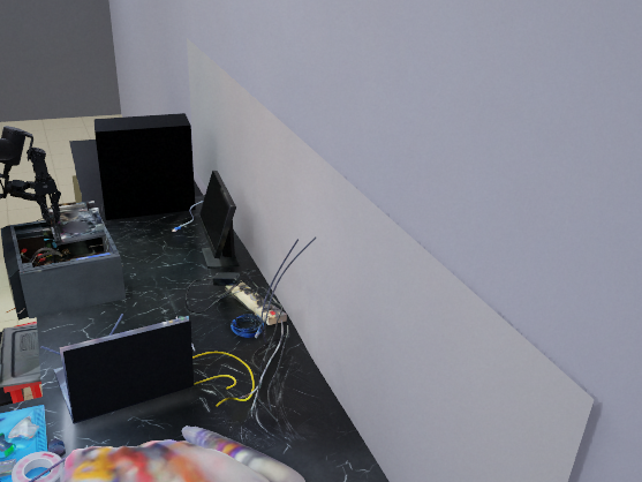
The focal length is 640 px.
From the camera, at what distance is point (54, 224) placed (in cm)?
244.5

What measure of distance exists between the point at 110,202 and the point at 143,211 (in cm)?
15.8

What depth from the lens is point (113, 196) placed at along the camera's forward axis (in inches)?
117.54

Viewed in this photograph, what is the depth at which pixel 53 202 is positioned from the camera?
7.902ft

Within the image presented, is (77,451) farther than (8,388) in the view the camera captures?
No

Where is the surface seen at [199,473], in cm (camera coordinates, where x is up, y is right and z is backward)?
(-57.6, -30.1, -157.8)

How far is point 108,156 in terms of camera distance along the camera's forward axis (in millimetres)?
2903

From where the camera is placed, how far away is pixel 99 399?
1814 millimetres

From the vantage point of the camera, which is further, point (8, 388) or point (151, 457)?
point (8, 388)

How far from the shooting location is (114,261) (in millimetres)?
2340

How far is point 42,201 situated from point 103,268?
348mm

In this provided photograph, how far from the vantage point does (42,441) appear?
1.755m

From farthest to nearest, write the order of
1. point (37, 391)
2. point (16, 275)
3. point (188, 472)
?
1. point (37, 391)
2. point (16, 275)
3. point (188, 472)

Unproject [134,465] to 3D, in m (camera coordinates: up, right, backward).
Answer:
(-0.558, -0.466, -1.586)

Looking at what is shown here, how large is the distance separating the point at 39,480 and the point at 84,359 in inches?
12.47

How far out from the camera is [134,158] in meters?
2.950

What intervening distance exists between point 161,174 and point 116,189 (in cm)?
21.4
